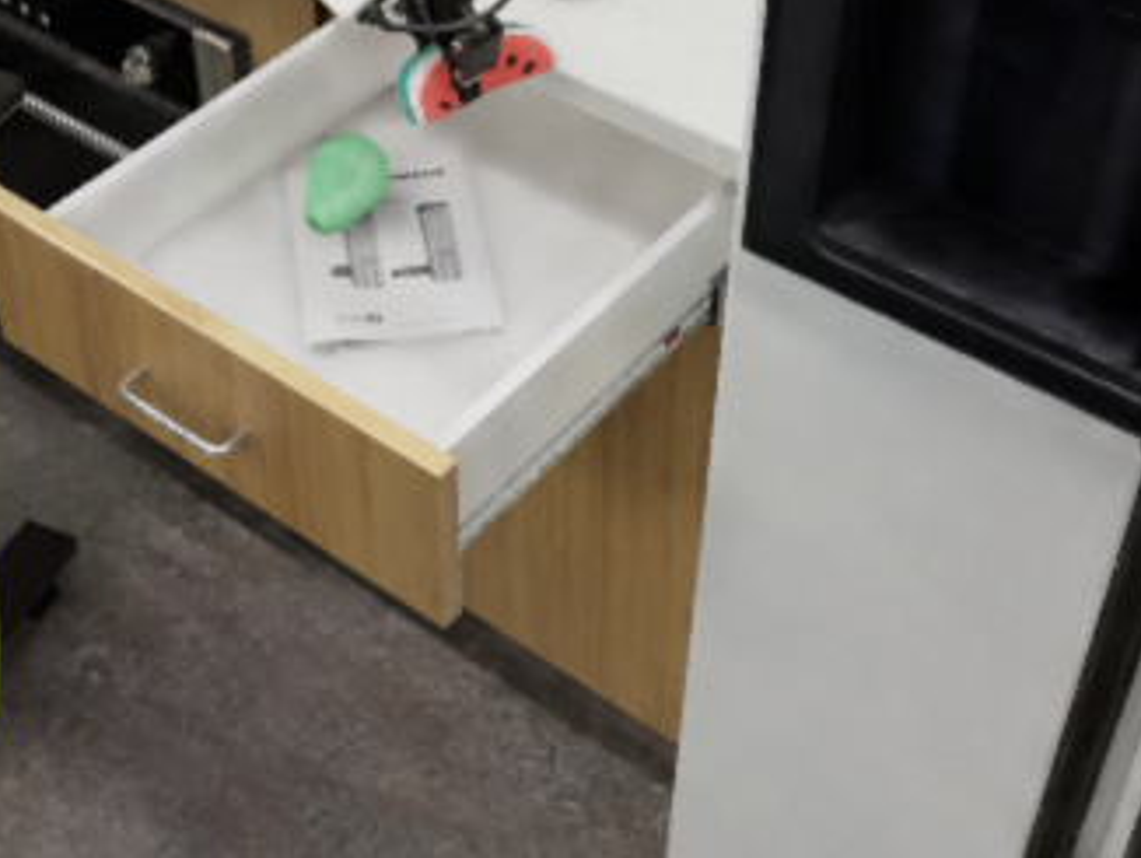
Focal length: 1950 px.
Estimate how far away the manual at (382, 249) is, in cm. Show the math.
Physical size ≈ 14.9 cm
Edge pixels: (298, 260), (482, 237)
Size in pixels = √((482 - 298)² + (260 - 237)²) = 185 px
Distance = focal length × physical size / size in pixels = 1950 × 14.9 / 185 = 157.1 cm
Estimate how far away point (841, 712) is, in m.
1.383
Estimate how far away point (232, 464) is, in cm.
138.1
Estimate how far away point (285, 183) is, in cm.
162.6
